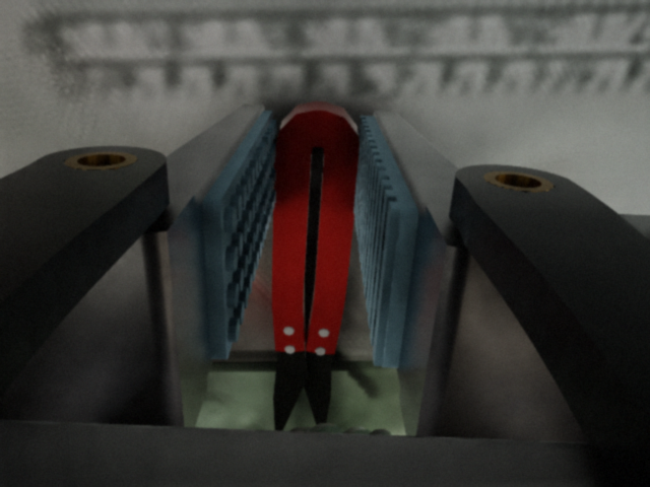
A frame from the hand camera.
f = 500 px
How far off is the red thread snips at <305, 364> from the surface at <531, 242>?
[A] 7.1 cm
[B] 11.9 cm
-> [B] 11.9 cm
What's the camera's distance to the red thread snips at <305, 364>?
[A] 1.7 cm
[B] 3.5 cm
[C] 14.4 cm
[D] 7.1 cm
-> [C] 14.4 cm
Estimate how far from the lens the surface at <112, 60> is.
[A] 34.7 cm
[B] 10.8 cm
[C] 19.4 cm
-> [B] 10.8 cm
